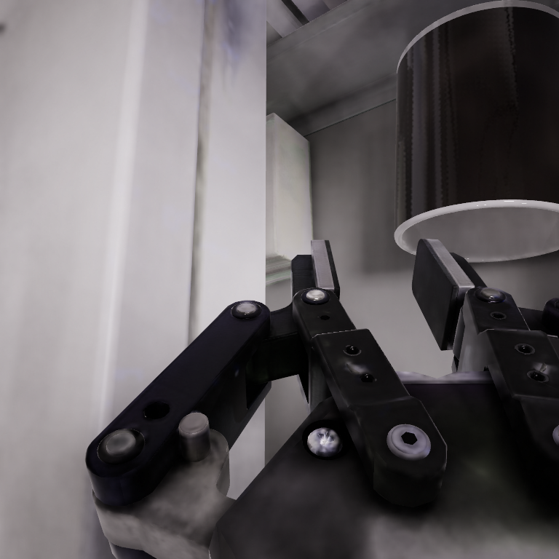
For the point at (102,391) versus the point at (151,522), the deeper object is the point at (102,391).
For the point at (545,300) versus the point at (279,512), the deeper object is the point at (545,300).
For the point at (375,36) versus the point at (536,89), the deeper object is the point at (375,36).
The distance from the camera to the point at (236,375) is 0.106 m.
A string stretched from the point at (151,522) to the point at (236,375) would measure 0.036 m.
